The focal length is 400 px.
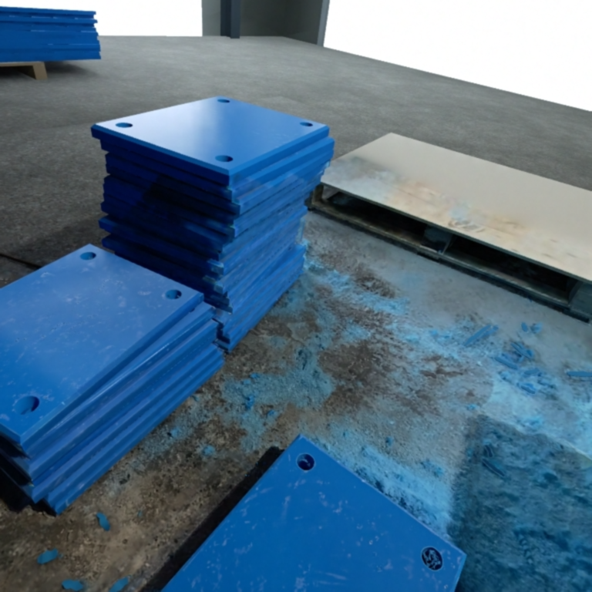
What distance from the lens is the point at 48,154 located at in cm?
214.9

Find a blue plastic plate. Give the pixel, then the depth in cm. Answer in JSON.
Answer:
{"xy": [104, 297], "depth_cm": 96.4}

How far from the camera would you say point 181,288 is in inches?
40.40

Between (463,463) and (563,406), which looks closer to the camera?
(463,463)

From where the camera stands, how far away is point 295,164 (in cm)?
103.2

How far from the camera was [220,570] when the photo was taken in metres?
0.685

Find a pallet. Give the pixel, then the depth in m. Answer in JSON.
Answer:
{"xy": [440, 196], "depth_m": 1.911}

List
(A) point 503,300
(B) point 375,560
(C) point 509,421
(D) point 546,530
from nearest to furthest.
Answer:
(B) point 375,560 < (D) point 546,530 < (C) point 509,421 < (A) point 503,300

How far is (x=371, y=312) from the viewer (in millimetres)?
1414

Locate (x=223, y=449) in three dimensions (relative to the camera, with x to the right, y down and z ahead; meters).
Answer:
(-0.172, 0.362, 0.953)

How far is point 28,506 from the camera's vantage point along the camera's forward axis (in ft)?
2.626

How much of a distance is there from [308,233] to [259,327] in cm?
66.4

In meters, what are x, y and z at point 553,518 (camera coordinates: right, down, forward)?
(0.578, 0.500, 0.906)

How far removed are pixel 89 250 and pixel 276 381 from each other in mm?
629

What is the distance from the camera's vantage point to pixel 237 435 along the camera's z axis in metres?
0.984

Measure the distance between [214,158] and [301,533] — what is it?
0.763m

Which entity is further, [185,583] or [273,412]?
[273,412]

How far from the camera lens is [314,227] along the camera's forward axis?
1869 mm

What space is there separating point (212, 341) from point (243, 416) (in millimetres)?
209
